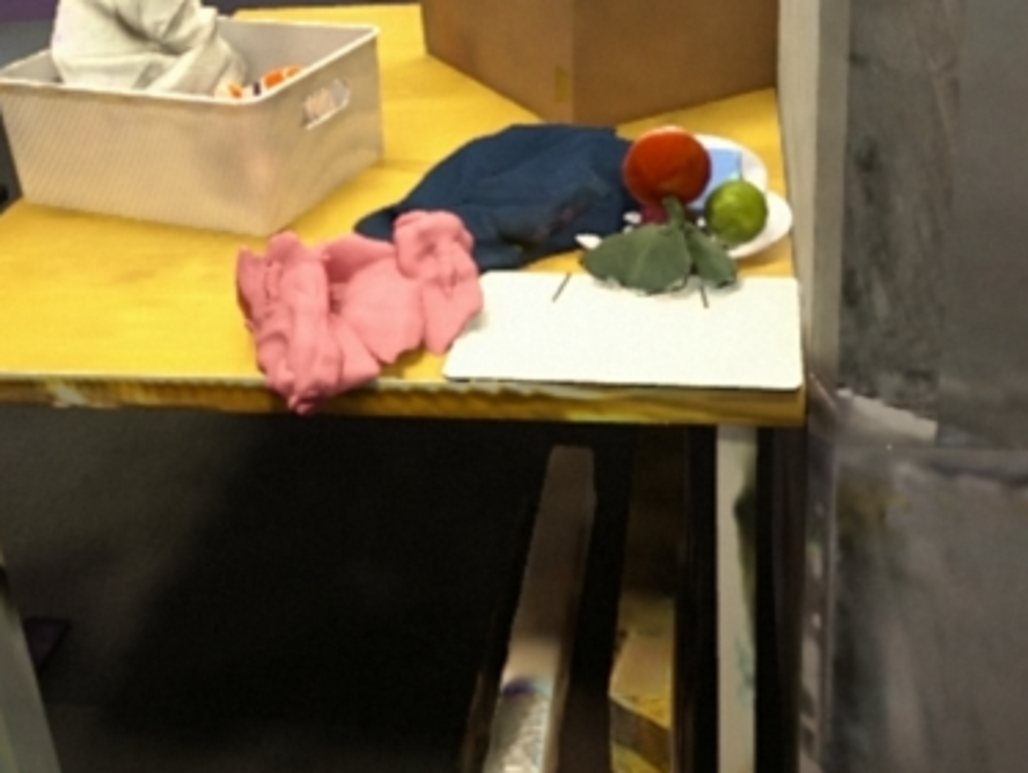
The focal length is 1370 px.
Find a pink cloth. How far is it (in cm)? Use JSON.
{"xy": [339, 317], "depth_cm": 126.5}
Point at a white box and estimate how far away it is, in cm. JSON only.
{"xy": [94, 163], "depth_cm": 155.9}
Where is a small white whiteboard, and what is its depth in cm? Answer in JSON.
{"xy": [487, 345], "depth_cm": 122.3}
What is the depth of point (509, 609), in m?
1.699
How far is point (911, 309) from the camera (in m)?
1.083
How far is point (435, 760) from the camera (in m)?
1.759
